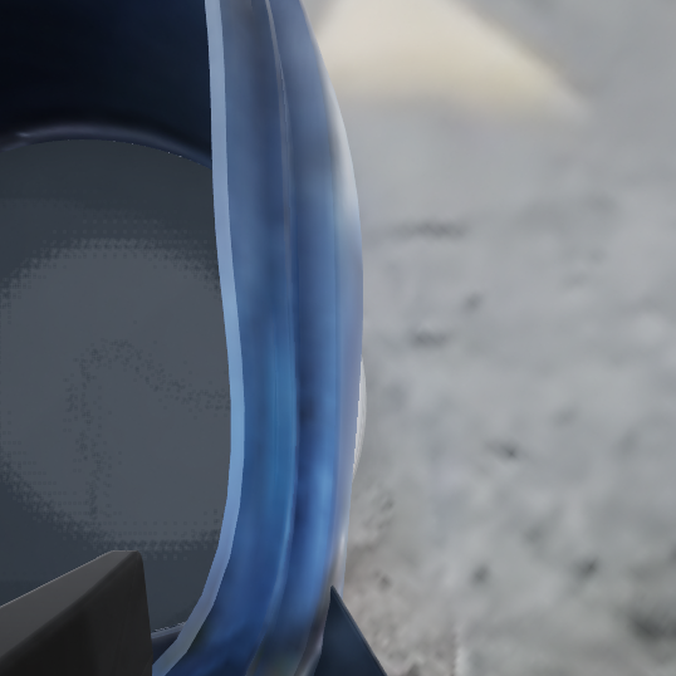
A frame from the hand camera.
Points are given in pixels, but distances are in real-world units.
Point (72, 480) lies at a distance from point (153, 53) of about 15.7 centimetres.
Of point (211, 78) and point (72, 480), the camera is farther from point (72, 480).
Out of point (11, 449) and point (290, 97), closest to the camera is point (290, 97).
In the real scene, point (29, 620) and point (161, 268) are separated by 29.2 centimetres, point to point.
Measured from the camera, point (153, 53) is 26.4 centimetres away.
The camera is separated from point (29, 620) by 6.1 centimetres.
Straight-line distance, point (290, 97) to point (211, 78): 2.2 centimetres.
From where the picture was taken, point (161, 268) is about 34.5 centimetres away.
